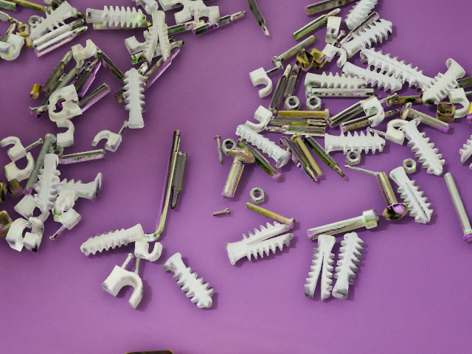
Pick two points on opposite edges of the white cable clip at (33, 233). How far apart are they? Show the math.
Physical span ~ 1.5 cm
Edges: (29, 250), (38, 219)
Span in the image = sqrt((38 - 29)**2 + (250 - 219)**2) = 32 px
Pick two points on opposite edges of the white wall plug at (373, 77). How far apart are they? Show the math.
Physical span ~ 3.1 cm
Edges: (343, 66), (401, 87)
Span in the image = sqrt((401 - 343)**2 + (87 - 66)**2) = 62 px
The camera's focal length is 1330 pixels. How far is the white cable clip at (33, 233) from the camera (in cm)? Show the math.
Distance = focal length * physical span / span in the image = 1330 * 1.5 / 32 = 62.3 cm
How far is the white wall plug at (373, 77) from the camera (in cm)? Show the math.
Distance = focal length * physical span / span in the image = 1330 * 3.1 / 62 = 66.5 cm
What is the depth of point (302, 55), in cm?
66.6
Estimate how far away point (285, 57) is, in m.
0.671
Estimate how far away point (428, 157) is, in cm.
63.8
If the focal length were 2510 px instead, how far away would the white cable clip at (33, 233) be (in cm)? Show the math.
Distance = focal length * physical span / span in the image = 2510 * 1.5 / 32 = 117.7 cm
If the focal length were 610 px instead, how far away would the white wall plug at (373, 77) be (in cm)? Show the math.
Distance = focal length * physical span / span in the image = 610 * 3.1 / 62 = 30.5 cm
